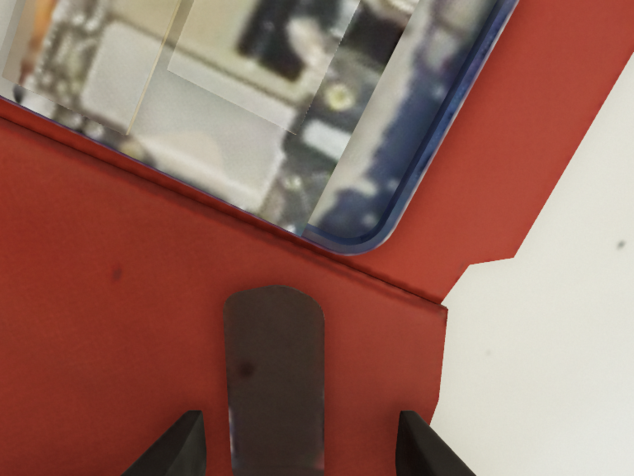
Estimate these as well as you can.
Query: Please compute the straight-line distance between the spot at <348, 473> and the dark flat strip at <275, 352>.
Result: 3.5 cm.
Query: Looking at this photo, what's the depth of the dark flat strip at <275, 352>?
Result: 10.2 cm.
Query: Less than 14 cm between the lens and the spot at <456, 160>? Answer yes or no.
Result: Yes.
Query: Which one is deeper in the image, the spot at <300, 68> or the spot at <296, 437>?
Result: The spot at <296, 437>.
